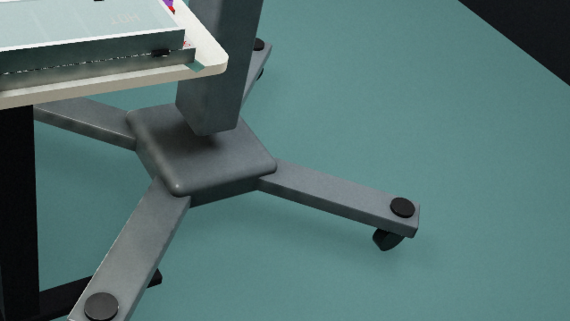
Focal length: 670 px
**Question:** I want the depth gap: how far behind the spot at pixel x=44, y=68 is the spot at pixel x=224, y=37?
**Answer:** About 1.4 feet

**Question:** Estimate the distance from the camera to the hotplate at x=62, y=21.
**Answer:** About 2.8 feet

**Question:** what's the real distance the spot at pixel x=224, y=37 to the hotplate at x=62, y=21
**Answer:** About 1.4 feet

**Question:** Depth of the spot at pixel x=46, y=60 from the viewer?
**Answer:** About 2.7 feet

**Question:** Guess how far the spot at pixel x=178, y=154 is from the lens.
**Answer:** About 4.7 feet

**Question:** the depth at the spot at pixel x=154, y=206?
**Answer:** About 4.4 feet

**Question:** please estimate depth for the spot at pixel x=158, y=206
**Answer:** About 4.4 feet

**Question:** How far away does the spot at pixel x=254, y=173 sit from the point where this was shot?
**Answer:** About 4.8 feet

